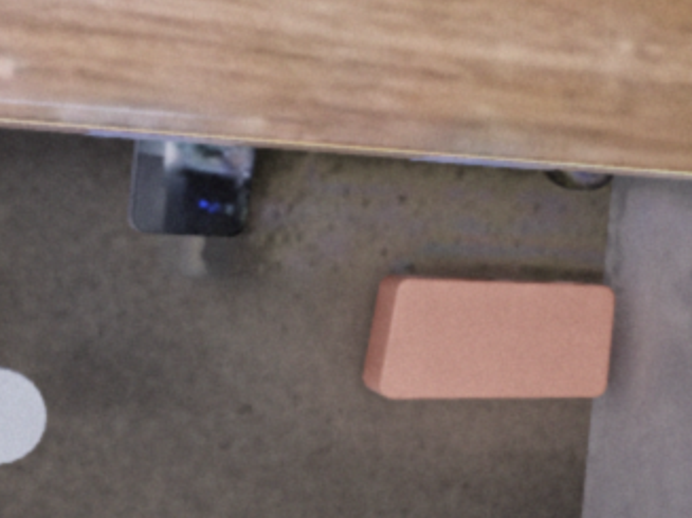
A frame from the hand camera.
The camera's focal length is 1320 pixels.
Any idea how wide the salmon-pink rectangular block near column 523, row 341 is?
102 mm
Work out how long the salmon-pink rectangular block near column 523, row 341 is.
214 mm
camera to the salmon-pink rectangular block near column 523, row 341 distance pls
1144 mm
